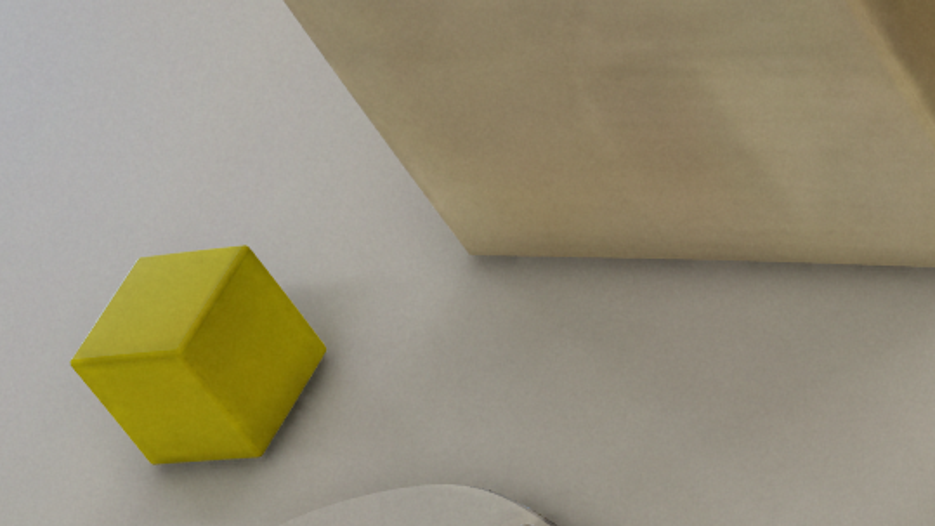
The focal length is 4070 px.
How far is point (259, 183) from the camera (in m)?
0.868
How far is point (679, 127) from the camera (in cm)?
73.8
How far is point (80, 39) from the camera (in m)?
0.952
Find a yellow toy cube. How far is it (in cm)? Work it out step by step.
Position in the image: (186, 327)
Edges: (130, 269), (270, 441)
Size in pixels = √((270 - 130)² + (441 - 269)²) = 222 px
Physical size ≈ 4.6 cm
Depth = focal length × physical size / size in pixels = 4070 × 4.6 / 222 = 84.3 cm
